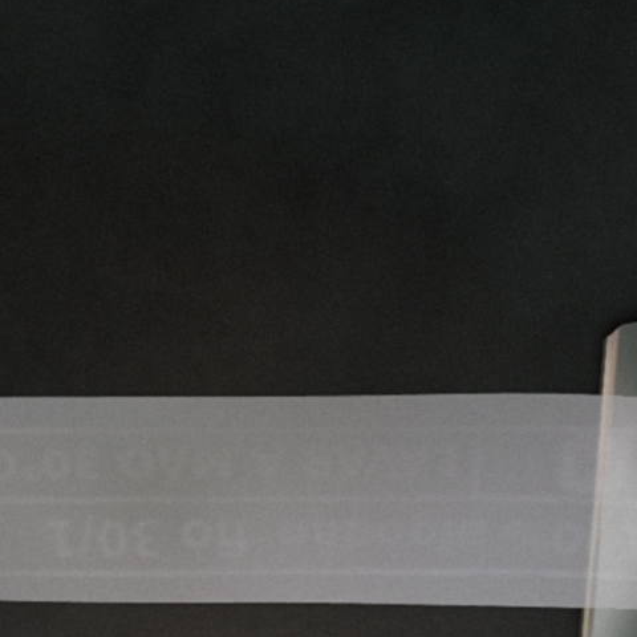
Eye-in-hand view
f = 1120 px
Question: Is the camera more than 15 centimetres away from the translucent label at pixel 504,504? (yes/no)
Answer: No

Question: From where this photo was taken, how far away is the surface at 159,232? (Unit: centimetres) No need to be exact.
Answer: The depth is 17 centimetres.

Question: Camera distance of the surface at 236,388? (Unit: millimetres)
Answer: About 179 millimetres.

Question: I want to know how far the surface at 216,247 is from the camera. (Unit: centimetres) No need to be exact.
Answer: It's 17 centimetres away.

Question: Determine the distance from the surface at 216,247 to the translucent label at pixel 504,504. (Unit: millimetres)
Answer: approx 70 millimetres

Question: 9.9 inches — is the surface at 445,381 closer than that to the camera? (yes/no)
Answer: Yes

